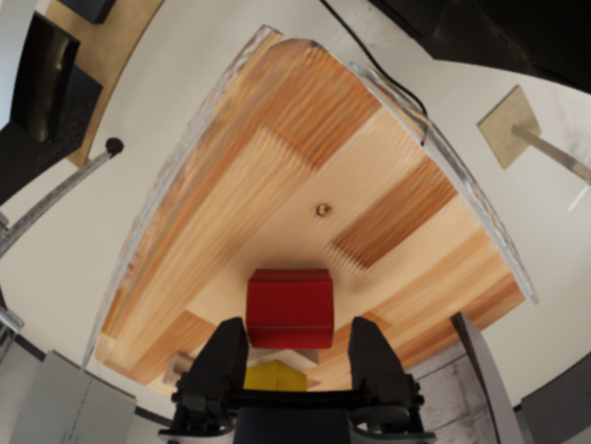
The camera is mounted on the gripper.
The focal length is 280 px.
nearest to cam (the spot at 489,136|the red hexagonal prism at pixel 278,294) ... the red hexagonal prism at pixel 278,294
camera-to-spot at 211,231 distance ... 0.139 m
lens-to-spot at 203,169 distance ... 0.120 m
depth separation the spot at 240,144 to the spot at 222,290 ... 0.052 m
